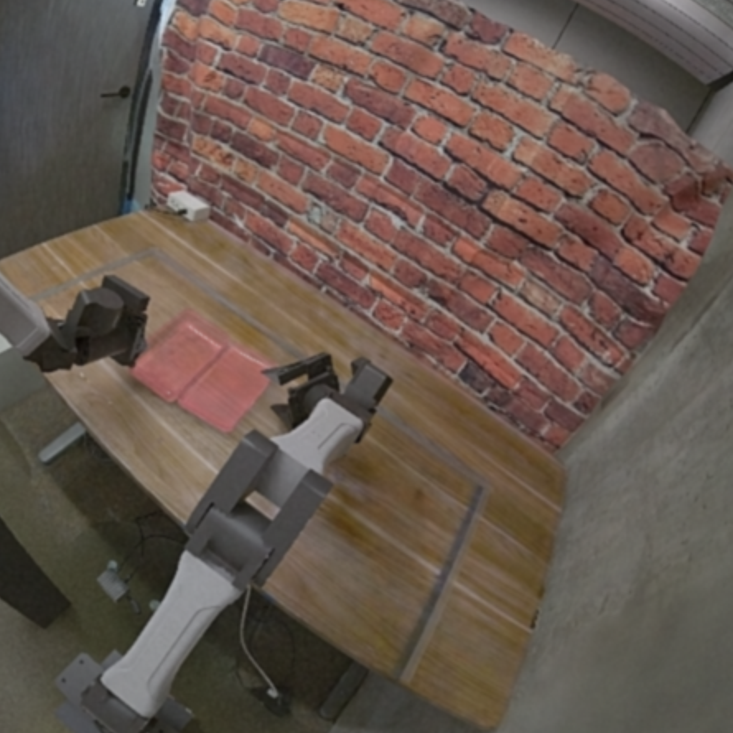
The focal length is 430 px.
Give me the direct distance from the pink pencil case seen at (229, 391) to the white power outlet box seen at (186, 200).
=> Close to 76.6 centimetres.
Work out whether the pink pencil case seen at (229, 391) or the white power outlet box seen at (186, 200) is the more distant one.
=> The white power outlet box is more distant.
Verify: the point at (43, 432) has smaller depth from the camera than the point at (331, 709). Reply YES or NO.
=> NO
